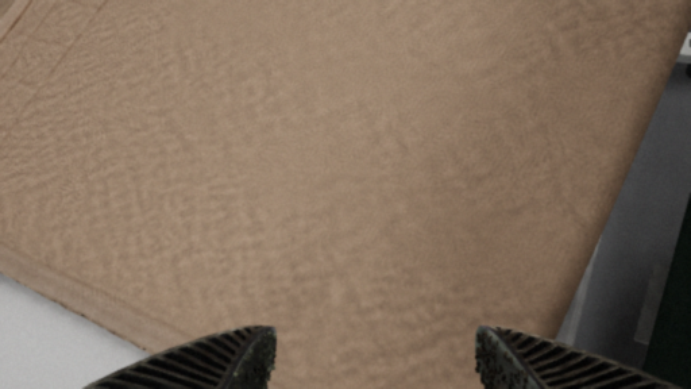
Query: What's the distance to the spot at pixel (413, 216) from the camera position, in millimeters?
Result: Somewhere near 288 millimeters.
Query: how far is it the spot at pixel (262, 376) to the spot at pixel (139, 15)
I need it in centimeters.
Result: Best guess: 29.6 centimeters.
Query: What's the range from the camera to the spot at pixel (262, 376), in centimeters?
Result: Maybe 16.2 centimeters.
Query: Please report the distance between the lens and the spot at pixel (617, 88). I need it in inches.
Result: The camera is 10.8 inches from the spot at pixel (617, 88).
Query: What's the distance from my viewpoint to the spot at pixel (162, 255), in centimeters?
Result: 32.4 centimeters, roughly.
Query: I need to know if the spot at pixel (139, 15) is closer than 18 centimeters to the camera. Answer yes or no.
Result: No.
